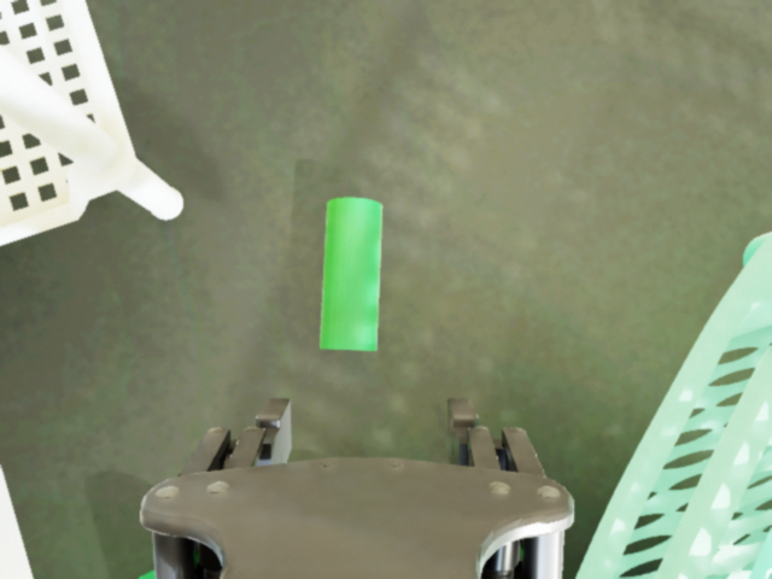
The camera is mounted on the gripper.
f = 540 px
L/R offset to the short green rod @ [357, 328] from the tips in cm? Tell me briefly. -> Roughly 0.9 cm left.
Report fingertip-to-pixel [770, 491] range. Give it in cm. Answer in a sentence. -> It's 20.3 cm.
How far do I shift left or right to line up with pixel [334, 228] in cm? Tell me briefly. -> Estimate: 2.1 cm left.
Estimate the straight-line distance from the gripper tips to pixel [735, 335]. Give it in cm. Tell me briefly. -> 24.3 cm from the fingertips.
How far ahead, along the approach direction, is the short green rod @ [357, 328] from the gripper fingers in cm? Tell me briefly. -> Still 9.4 cm.
find the forward offset of pixel [334, 228] from the fingertips along the approach axis
Give it in cm. Tell me briefly. -> 10.9 cm or so.
What vertical offset, in the gripper frame, lies between the short green rod @ [357, 328] and the gripper's approach axis in cm? Answer in a sentence. -> You need 1.4 cm up.
